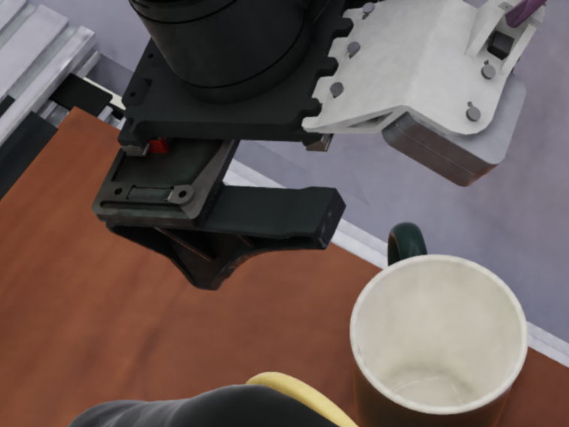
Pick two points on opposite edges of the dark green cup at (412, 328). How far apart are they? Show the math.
Real span ≈ 8.6 cm
Edge pixels: (349, 328), (527, 328)
Span in pixels = 527 - 349 = 178 px
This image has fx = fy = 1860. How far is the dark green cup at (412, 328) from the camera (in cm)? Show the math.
Distance from the camera = focal length * real span / span in pixels = 1860 * 8.6 / 178 = 89.9 cm
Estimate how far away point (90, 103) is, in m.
1.110
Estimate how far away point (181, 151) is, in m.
0.732
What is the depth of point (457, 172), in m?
0.682
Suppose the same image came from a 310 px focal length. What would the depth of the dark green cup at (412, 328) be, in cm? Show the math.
Distance from the camera = focal length * real span / span in pixels = 310 * 8.6 / 178 = 15.0 cm
